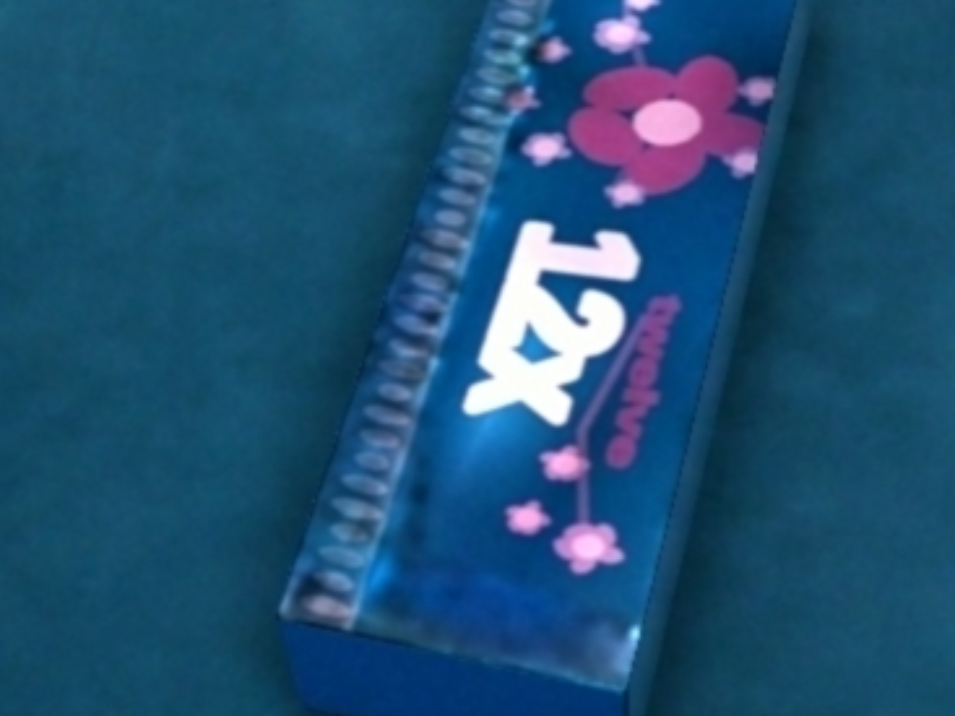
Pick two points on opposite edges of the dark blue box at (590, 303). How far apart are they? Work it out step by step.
True span ≈ 5.7 cm
Opposite edges: (398, 257), (733, 338)
Apparent span = √((733 − 398)² + (338 − 257)²) = 345 px
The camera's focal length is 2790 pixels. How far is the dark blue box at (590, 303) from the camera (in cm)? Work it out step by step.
Distance from the camera = focal length × true span ÷ apparent span = 2790 × 5.7 ÷ 345 = 46.1 cm
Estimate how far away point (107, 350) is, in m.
0.486
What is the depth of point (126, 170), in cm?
50.6
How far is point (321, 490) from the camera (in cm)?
42.9
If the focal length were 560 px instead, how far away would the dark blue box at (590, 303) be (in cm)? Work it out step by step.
Distance from the camera = focal length × true span ÷ apparent span = 560 × 5.7 ÷ 345 = 9.3 cm
